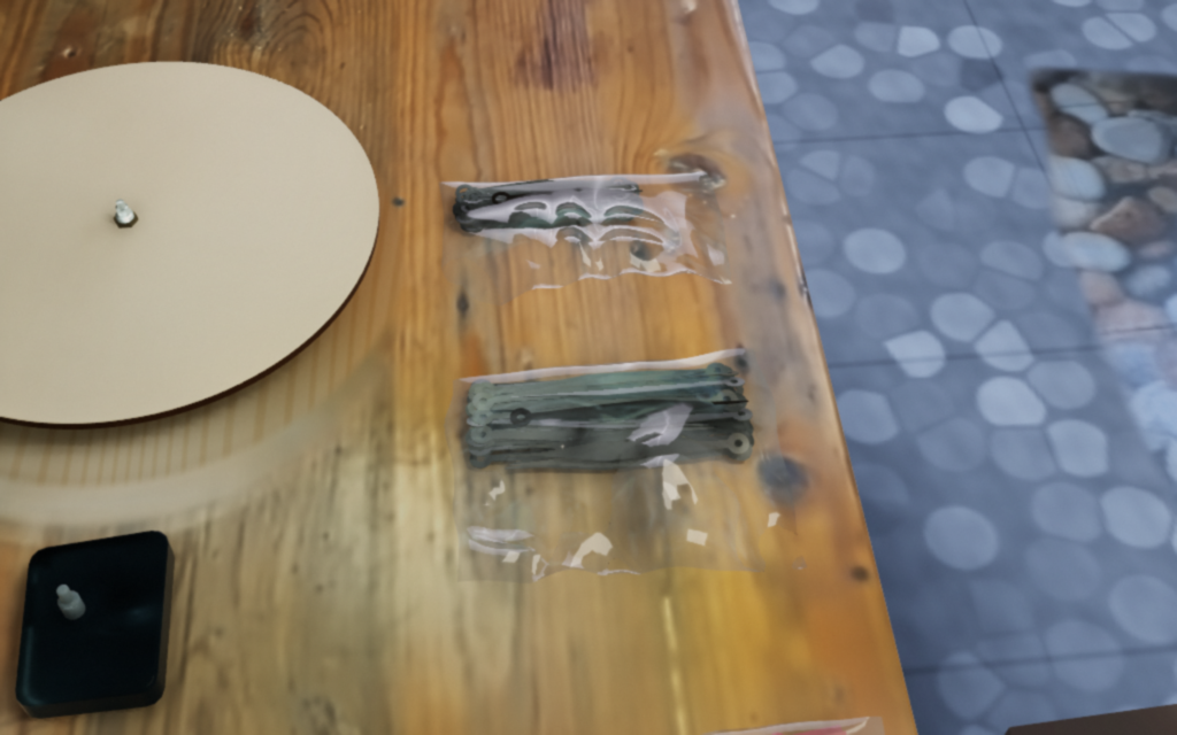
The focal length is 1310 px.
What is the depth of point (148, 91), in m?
0.600
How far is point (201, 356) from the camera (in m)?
0.505
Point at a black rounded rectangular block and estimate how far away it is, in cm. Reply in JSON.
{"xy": [85, 600], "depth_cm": 44.8}
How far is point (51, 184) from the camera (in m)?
0.561
